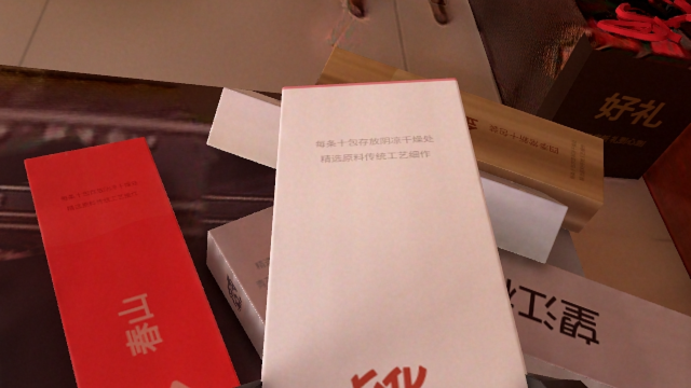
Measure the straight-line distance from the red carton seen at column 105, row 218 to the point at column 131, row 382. approx. 0.125 metres
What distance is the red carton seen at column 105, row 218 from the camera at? approx. 0.435 metres
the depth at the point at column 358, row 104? approx. 0.301 metres
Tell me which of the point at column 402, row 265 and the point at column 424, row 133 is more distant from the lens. the point at column 424, row 133
